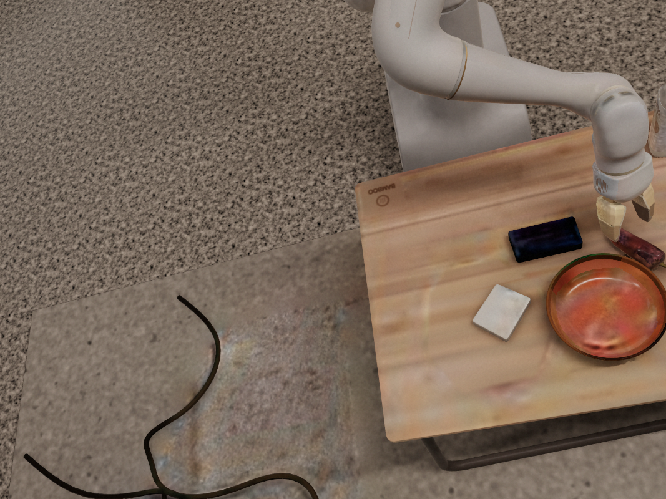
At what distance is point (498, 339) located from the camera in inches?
47.98

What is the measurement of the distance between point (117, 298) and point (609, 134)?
1631 millimetres

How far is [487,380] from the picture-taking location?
46.79 inches

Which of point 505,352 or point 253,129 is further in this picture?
point 253,129

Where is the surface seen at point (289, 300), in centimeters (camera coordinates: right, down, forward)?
(-13.1, 15.2, 191.9)

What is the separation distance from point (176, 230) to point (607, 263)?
142.9 centimetres

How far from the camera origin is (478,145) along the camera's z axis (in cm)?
170.7

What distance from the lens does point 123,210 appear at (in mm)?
2280

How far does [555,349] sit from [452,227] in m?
0.34

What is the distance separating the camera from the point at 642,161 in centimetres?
105.4

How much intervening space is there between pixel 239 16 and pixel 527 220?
1741 millimetres

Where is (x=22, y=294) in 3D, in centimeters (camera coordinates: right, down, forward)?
(-106.8, 15.4, 223.0)

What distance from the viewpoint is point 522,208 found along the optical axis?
1332mm

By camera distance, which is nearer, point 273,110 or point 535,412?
point 535,412

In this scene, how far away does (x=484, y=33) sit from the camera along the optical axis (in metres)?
1.81

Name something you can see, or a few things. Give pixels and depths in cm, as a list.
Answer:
- black rectangular block [533, 244]: 126.0 cm
- orange bowl [616, 297]: 118.2 cm
- white rectangular block [512, 305]: 122.3 cm

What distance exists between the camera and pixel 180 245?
2134mm

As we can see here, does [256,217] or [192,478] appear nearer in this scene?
[192,478]
